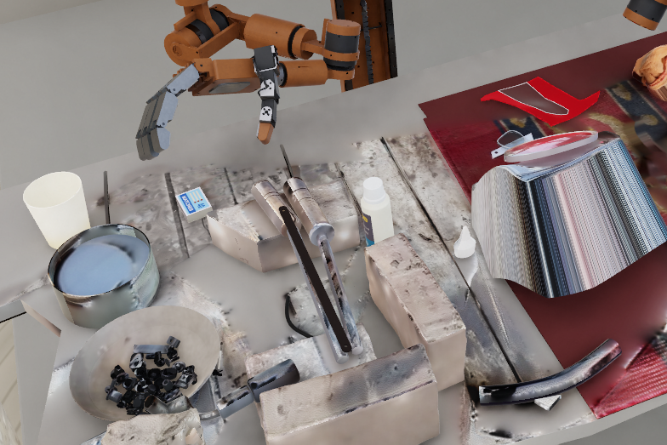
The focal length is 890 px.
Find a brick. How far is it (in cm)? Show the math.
Location: (390, 276)
Edge pixels: (374, 244), (464, 380)
Size in the image = √((464 - 374)² + (380 - 244)²) = 163 px
Physical size ≈ 23.5 cm
Depth = focal length × physical size / size in the image = 890 × 23.5 / 163 = 128.3 cm
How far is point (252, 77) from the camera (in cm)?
156.5
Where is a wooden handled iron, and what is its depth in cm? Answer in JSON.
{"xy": [304, 204], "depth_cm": 142.6}
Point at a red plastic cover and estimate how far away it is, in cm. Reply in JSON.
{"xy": [561, 111], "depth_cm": 176.3}
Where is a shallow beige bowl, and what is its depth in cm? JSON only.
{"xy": [88, 371], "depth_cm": 128.5}
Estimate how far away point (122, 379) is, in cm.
128.8
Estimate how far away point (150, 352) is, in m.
1.33
